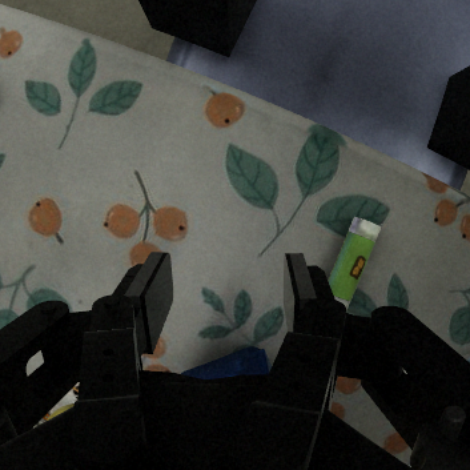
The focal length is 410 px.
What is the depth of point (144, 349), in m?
0.119
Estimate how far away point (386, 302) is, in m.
0.252
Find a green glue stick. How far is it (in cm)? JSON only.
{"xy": [360, 233], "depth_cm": 23.5}
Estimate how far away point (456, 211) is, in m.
0.256
